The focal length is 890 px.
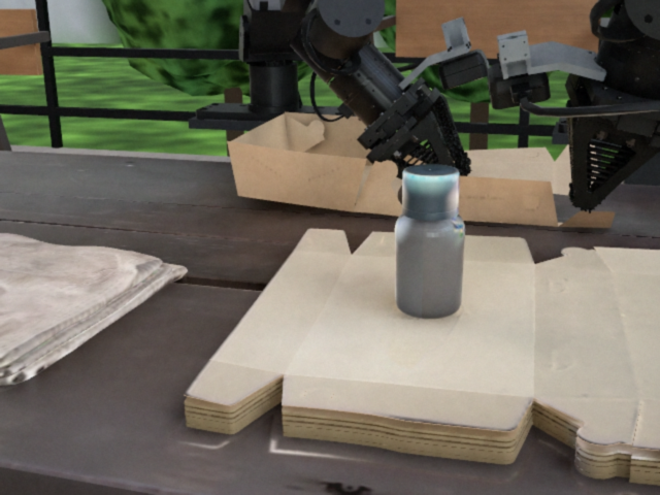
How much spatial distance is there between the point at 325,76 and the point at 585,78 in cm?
26.9

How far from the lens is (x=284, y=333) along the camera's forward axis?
503mm

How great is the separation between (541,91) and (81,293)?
34.3cm

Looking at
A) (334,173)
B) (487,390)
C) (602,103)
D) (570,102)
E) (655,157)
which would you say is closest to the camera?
(487,390)

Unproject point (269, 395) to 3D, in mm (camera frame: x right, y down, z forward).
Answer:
(-30, 74, 449)

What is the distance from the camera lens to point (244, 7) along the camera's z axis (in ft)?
3.637

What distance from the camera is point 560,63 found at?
60.9 centimetres

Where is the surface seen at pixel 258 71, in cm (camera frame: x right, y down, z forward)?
(-9.0, -22.1, 112.3)

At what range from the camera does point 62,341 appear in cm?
51.7

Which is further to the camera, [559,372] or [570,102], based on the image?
[570,102]

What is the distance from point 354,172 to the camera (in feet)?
2.508

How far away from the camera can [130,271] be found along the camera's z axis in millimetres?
595

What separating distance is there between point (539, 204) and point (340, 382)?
351mm

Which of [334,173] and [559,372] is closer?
[559,372]

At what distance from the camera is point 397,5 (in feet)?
6.568

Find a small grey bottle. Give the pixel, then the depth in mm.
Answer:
[433,263], 506 mm

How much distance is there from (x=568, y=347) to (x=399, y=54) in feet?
5.342

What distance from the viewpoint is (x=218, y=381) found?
1.462 feet
